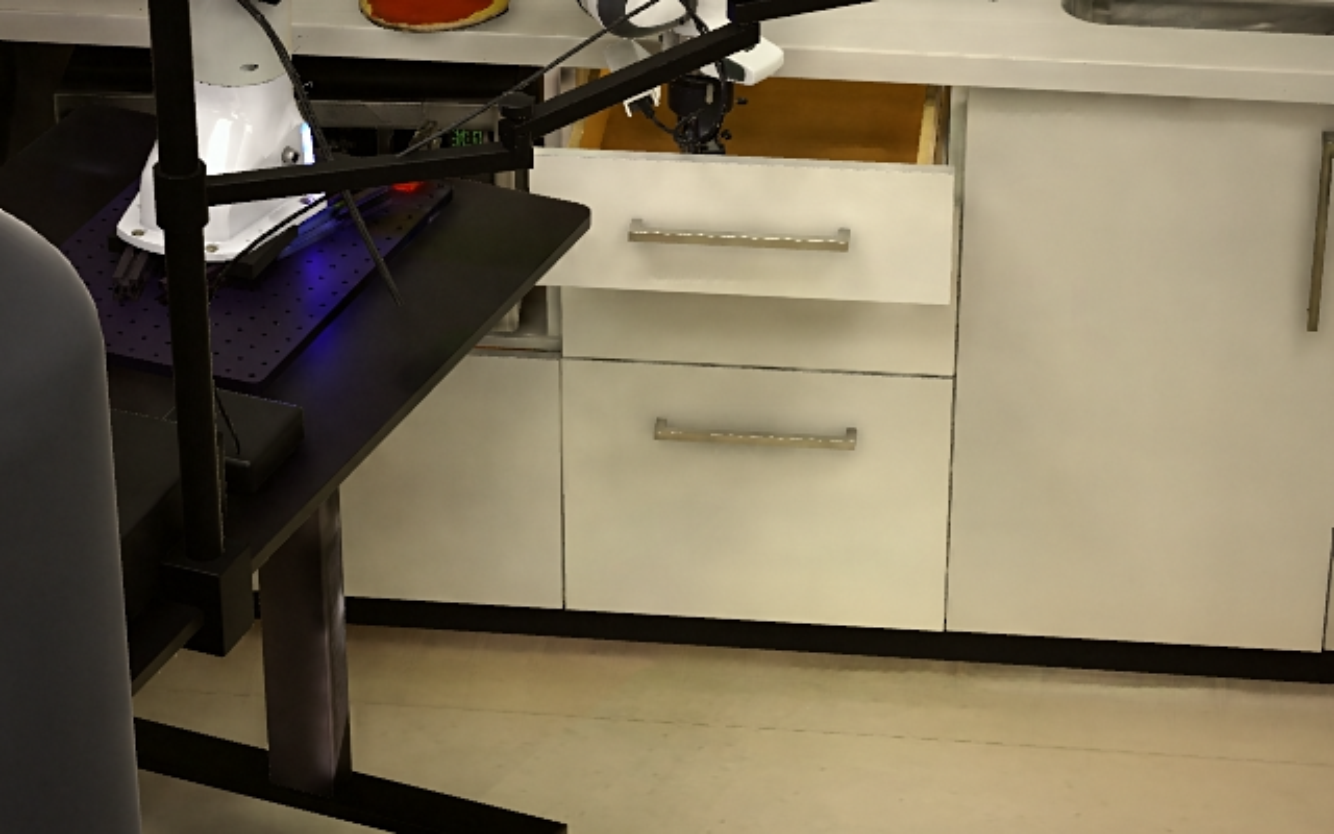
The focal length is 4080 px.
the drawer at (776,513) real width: 1.5 feet
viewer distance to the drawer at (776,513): 15.8 feet
